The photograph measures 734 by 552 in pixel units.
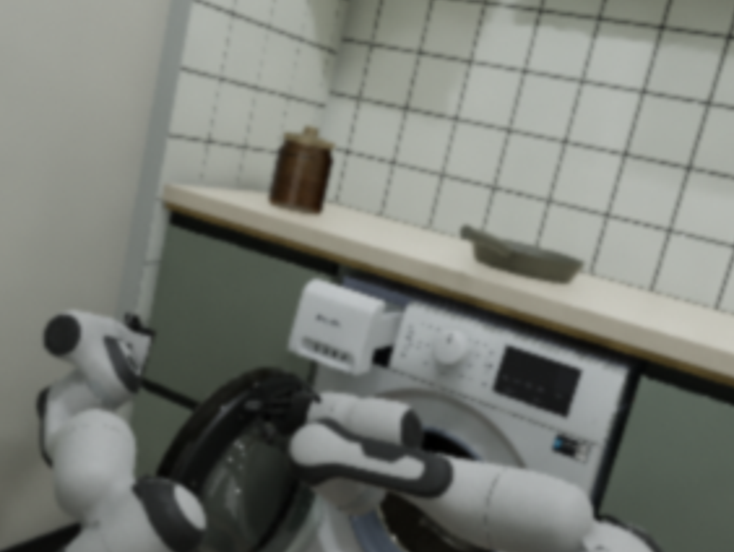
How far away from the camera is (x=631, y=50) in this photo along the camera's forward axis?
6.937 ft

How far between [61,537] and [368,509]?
1.117 m

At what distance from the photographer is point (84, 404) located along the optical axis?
4.615 feet

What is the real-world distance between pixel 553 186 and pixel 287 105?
0.719 meters

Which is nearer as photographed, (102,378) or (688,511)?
(102,378)

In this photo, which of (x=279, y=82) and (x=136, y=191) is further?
(x=279, y=82)

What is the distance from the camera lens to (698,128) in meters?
2.051

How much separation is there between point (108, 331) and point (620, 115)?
131.9 cm

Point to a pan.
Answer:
[553, 269]

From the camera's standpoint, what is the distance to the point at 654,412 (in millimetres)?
1525

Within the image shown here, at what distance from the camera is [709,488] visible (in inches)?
58.59

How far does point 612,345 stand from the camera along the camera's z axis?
5.098ft

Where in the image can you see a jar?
[303, 175]

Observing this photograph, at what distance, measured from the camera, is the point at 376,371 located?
1.757 metres

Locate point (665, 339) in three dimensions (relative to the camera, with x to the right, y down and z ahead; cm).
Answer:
(50.1, 10.9, 149.8)

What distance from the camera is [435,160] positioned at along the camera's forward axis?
235.0 centimetres

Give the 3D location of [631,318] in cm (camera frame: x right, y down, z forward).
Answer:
(46.4, 7.7, 156.4)

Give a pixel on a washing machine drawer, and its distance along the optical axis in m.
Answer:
(331, 339), 1.648 m

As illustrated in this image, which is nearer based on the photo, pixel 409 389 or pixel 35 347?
pixel 409 389

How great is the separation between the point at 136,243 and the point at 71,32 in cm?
49.5
